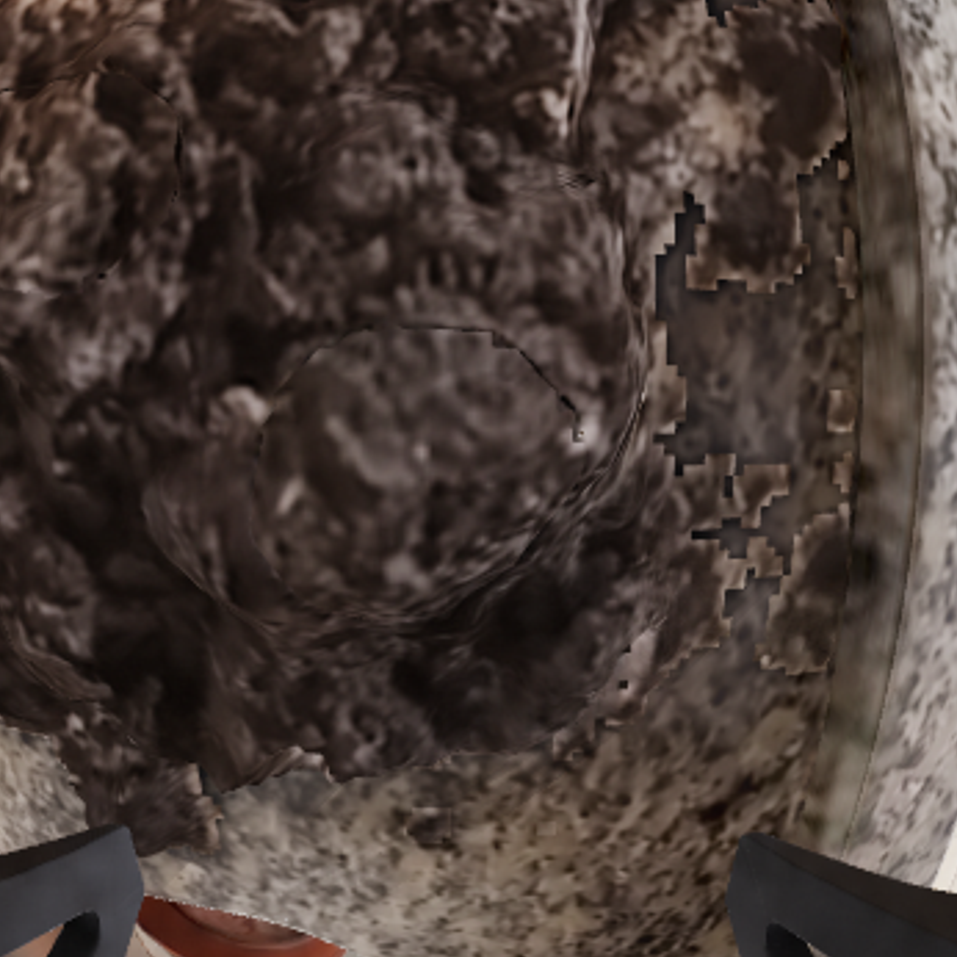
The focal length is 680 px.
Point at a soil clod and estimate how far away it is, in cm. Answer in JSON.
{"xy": [358, 432], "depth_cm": 8.6}
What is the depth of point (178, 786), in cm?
13.4
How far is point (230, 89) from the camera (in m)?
0.099
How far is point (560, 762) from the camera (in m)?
0.135
